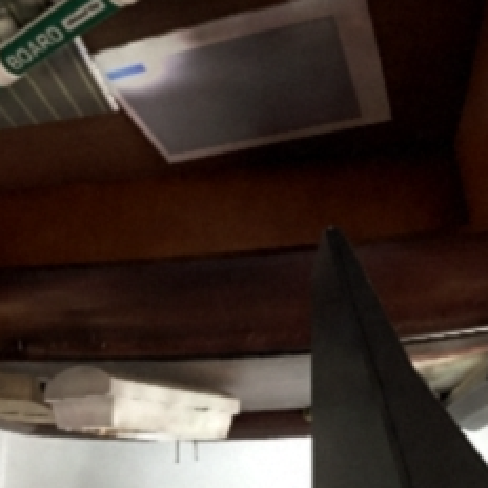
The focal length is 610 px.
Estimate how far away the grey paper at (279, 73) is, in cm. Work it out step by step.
Real size ≈ 12.7 cm
Opposite edges: (126, 109), (378, 51)
Apparent size = √((378 − 126)² + (109 − 51)²) = 259 px
Distance from the camera = focal length × real size / apparent size = 610 × 12.7 / 259 = 29.9 cm
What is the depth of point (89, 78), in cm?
28.2
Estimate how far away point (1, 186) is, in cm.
39.3
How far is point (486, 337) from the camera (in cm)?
31.2
